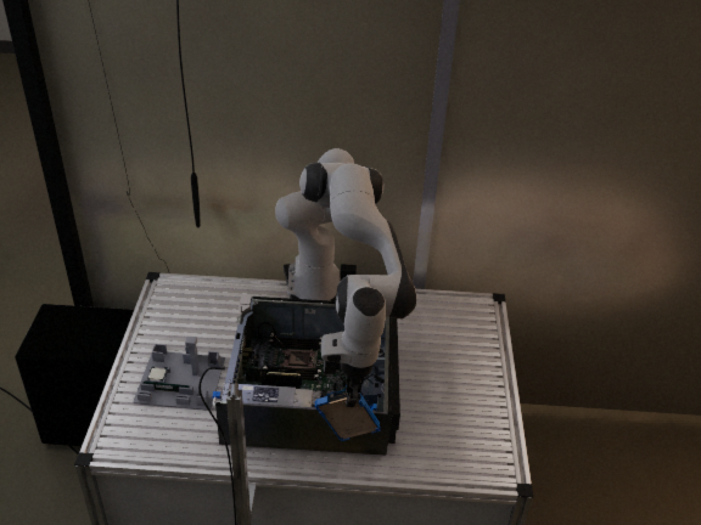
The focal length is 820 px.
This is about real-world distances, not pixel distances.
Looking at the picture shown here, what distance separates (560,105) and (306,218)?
86.1 cm

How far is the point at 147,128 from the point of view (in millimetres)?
2657

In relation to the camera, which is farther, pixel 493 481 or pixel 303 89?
pixel 303 89

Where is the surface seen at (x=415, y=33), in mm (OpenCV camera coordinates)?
(191, -672, 2410)

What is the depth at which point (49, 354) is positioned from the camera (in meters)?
2.884

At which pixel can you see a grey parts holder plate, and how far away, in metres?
(194,362), 2.366 metres

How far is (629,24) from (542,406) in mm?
1685

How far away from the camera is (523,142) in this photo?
2.620 m

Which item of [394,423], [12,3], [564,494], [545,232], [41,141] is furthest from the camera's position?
[564,494]

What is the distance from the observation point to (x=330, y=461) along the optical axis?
218.8cm

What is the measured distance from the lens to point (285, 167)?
8.934 ft

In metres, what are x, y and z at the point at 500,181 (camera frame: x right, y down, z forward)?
(0.495, -0.267, 2.715)

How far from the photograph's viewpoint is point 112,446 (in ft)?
7.210

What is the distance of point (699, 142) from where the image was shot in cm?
258.8

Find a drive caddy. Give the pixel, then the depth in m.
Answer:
(336, 411), 2.001 m

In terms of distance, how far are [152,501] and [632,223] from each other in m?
1.777

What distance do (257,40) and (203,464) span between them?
1.237 m

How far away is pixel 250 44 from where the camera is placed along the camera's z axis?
2.457 m

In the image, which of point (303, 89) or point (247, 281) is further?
point (247, 281)
